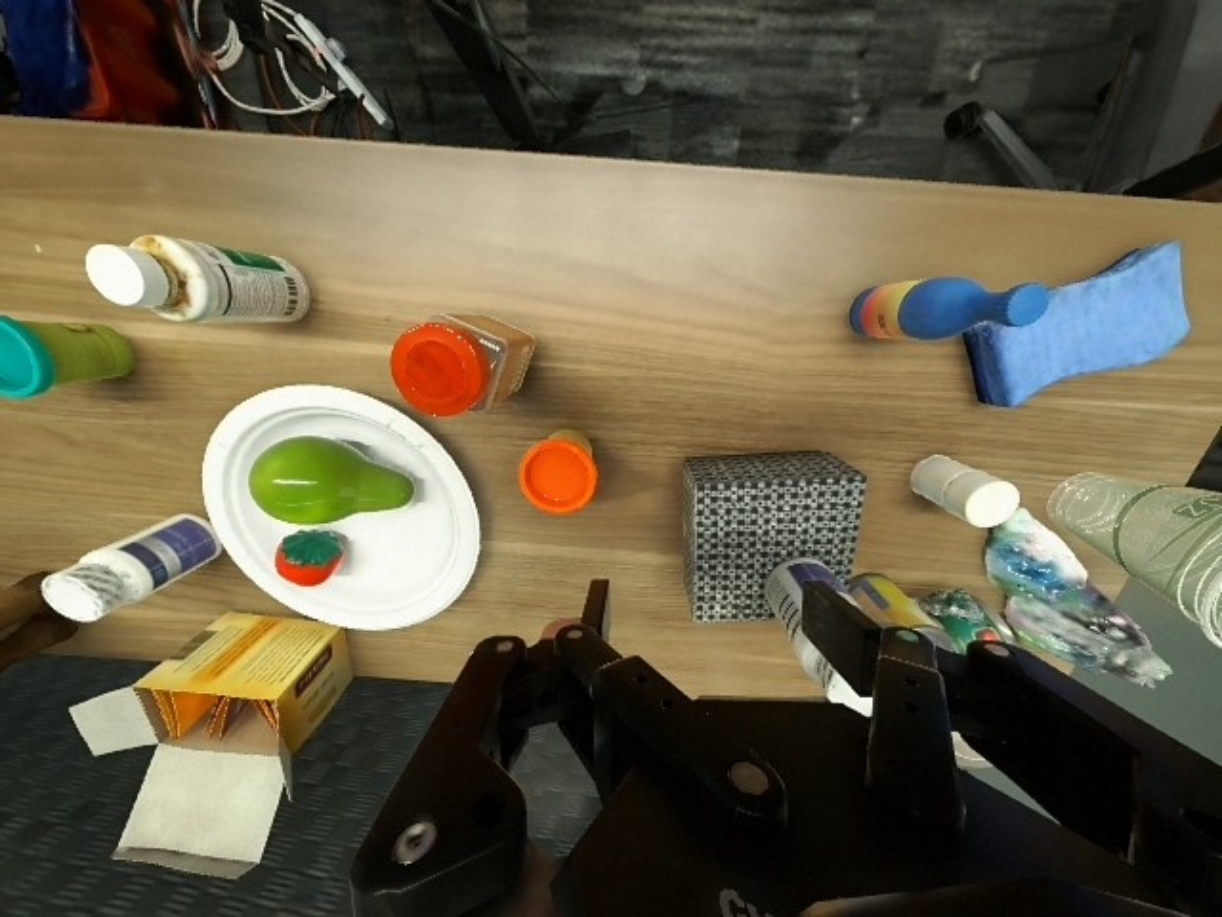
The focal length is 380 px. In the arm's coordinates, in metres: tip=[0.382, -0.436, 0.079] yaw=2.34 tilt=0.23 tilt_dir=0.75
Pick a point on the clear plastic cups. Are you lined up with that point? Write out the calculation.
Clear plastic cups: at (1180, 554)
Going straight down, the gripper lands at: (662, 463)
Gap right in the image ≈ 0.294 m
Gap up in the image ≈ -0.027 m
Image right, in the arm's axes = (cos(yaw), sin(yaw)) = (cos(2.34), sin(2.34)) = (-0.696, 0.718)
Image up, in the arm's axes = (-sin(yaw), cos(yaw)) = (-0.718, -0.696)
Move = gap right × image right + gap up × image up = 0.294 × (-0.696, 0.718) + (-0.027) × (-0.718, -0.696) = (-0.185, 0.230) m
Goal = tip + move = (0.382, -0.436) + (-0.185, 0.230) = (0.197, -0.206) m
Length of the move = √((-0.185)² + 0.230²) = 0.295 m
Lined up (within 0.02 m)? 0.295 ≥ 0.02, so no
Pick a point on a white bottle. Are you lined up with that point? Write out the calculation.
White bottle: at (262, 277)
Going straight down, the gripper lands at: (662, 463)
Gap right in the image ≈ -0.248 m
Gap up in the image ≈ 0.136 m
Image right, in the arm's axes = (cos(yaw), sin(yaw)) = (cos(2.34), sin(2.34)) = (-0.696, 0.718)
Image up, in the arm's axes = (-sin(yaw), cos(yaw)) = (-0.718, -0.696)
Move = gap right × image right + gap up × image up = -0.248 × (-0.696, 0.718) + 0.136 × (-0.718, -0.696) = (0.075, -0.273) m
Goal = tip + move = (0.382, -0.436) + (0.075, -0.273) = (0.457, -0.709) m
Length of the move = √(0.075² + (-0.273)²) = 0.283 m
Lined up (within 0.02 m)? 0.283 ≥ 0.02, so no
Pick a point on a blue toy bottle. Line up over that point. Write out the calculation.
Blue toy bottle: at (902, 312)
Going straight down, the gripper lands at: (662, 463)
Gap right in the image ≈ 0.125 m
Gap up in the image ≈ 0.109 m
Image right, in the arm's axes = (cos(yaw), sin(yaw)) = (cos(2.34), sin(2.34)) = (-0.696, 0.718)
Image up, in the arm's axes = (-sin(yaw), cos(yaw)) = (-0.718, -0.696)
Move = gap right × image right + gap up × image up = 0.125 × (-0.696, 0.718) + 0.109 × (-0.718, -0.696) = (-0.165, 0.014) m
Goal = tip + move = (0.382, -0.436) + (-0.165, 0.014) = (0.217, -0.422) m
Length of the move = √((-0.165)² + 0.014²) = 0.166 m
Already lined up (within 0.02 m)? 0.166 ≥ 0.02, so no
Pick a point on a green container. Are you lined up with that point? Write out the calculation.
Green container: at (96, 358)
Going straight down, the gripper lands at: (662, 463)
Gap right in the image ≈ -0.395 m
Gap up in the image ≈ 0.090 m
Image right, in the arm's axes = (cos(yaw), sin(yaw)) = (cos(2.34), sin(2.34)) = (-0.696, 0.718)
Image up, in the arm's axes = (-sin(yaw), cos(yaw)) = (-0.718, -0.696)
Move = gap right × image right + gap up × image up = -0.395 × (-0.696, 0.718) + 0.090 × (-0.718, -0.696) = (0.210, -0.346) m
Goal = tip + move = (0.382, -0.436) + (0.210, -0.346) = (0.592, -0.782) m
Length of the move = √(0.210² + (-0.346)²) = 0.405 m
Lined up (within 0.02 m)? 0.405 ≥ 0.02, so no
